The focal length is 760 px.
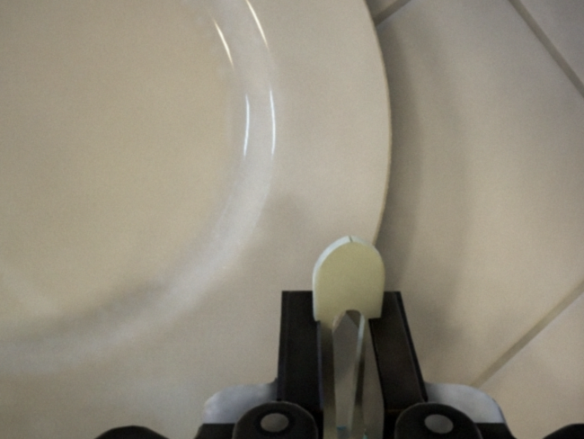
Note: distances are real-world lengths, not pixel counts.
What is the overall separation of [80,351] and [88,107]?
0.230 feet

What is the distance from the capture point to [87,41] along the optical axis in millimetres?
225

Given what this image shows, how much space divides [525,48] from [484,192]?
53 mm

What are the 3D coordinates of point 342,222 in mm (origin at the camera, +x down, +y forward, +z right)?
(1, 217, 14)

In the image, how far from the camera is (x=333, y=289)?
0.133 meters

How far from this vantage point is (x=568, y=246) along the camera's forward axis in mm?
253

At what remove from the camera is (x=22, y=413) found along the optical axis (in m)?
0.199

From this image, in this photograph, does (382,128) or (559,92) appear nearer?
(382,128)

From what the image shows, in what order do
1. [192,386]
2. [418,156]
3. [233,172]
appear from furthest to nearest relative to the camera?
1. [418,156]
2. [233,172]
3. [192,386]

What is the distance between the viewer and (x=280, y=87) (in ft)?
0.737

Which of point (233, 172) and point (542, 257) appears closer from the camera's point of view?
point (233, 172)

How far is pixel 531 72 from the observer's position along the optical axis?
0.258m

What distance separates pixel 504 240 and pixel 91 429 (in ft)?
0.460

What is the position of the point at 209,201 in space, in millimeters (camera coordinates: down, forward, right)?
(-5, 225, -24)

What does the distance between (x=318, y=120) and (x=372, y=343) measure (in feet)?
0.344

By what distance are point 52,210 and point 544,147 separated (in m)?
0.159

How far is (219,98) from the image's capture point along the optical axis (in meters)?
0.230

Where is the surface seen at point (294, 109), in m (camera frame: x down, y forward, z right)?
(-0.032, 0.223, 0.001)

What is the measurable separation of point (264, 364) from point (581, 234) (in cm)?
12.0

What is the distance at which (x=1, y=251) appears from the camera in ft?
0.701

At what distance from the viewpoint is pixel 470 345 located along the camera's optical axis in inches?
9.55

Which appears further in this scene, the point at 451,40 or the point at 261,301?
the point at 451,40

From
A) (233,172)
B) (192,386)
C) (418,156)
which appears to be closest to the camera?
(192,386)
